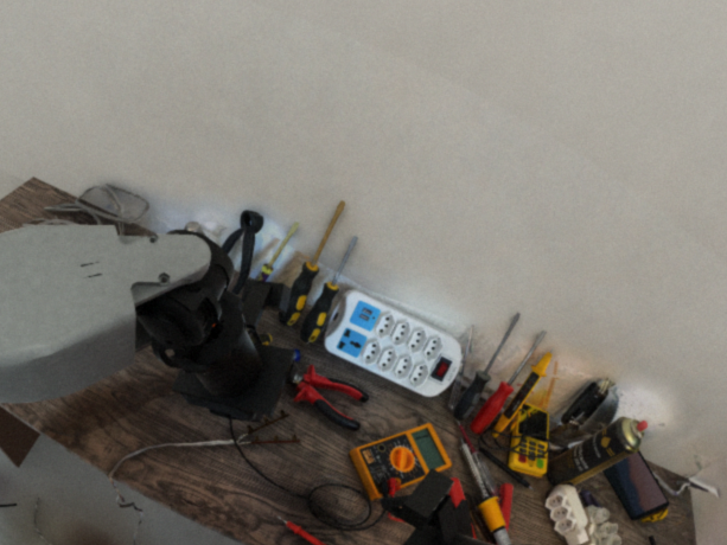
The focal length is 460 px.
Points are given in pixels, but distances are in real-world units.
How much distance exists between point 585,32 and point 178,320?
0.43 metres

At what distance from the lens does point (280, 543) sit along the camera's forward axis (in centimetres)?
45.9

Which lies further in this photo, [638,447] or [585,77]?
[638,447]

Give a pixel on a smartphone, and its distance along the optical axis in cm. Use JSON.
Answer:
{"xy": [639, 487], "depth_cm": 66.4}

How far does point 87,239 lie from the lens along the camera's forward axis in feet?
0.81

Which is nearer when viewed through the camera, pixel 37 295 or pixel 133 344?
pixel 37 295

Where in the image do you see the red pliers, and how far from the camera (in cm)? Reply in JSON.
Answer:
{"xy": [340, 418], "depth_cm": 57.6}

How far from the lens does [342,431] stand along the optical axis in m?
0.59

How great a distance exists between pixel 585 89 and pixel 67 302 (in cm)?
47.6

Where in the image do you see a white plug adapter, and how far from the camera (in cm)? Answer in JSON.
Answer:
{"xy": [568, 507], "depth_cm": 58.2}

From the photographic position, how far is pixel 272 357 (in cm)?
40.5

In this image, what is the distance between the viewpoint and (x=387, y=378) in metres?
0.65

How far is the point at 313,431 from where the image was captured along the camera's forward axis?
1.873 ft

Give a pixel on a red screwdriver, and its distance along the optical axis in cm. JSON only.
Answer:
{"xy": [476, 427], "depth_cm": 64.7}

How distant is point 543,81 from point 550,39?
44 mm

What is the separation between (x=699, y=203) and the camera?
17.32 inches

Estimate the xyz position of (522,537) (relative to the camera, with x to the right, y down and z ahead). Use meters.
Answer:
(0.240, 0.374, 0.569)

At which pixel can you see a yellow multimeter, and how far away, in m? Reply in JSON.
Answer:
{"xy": [384, 463], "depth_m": 0.552}

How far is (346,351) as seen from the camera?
2.109 ft

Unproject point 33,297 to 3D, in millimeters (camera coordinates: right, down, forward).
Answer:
(-184, 12, 214)

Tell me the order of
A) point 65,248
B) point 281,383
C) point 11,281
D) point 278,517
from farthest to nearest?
point 278,517
point 281,383
point 65,248
point 11,281

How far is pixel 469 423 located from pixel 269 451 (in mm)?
310

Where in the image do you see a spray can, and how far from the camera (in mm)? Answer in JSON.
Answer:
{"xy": [573, 469], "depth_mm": 613}
